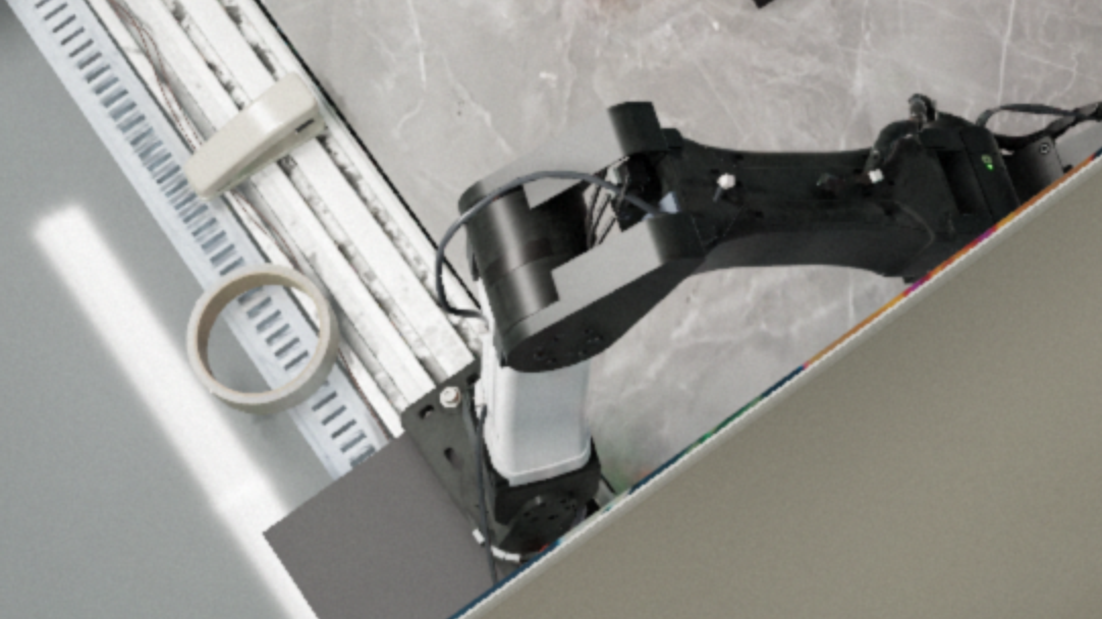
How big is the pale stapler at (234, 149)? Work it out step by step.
True size ≈ 9.9 cm
Edges: (187, 181), (313, 97)
Size in pixels = √((313 - 187)² + (181 - 97)²) = 151 px
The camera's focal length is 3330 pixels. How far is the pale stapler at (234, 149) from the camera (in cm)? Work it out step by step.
Depth = focal length · true size / size in pixels = 3330 · 9.9 / 151 = 218.3 cm
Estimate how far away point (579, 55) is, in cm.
217.4
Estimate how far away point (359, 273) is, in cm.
214.3
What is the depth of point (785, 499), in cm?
117.1
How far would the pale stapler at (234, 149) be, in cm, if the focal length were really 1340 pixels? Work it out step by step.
Depth = focal length · true size / size in pixels = 1340 · 9.9 / 151 = 87.9 cm
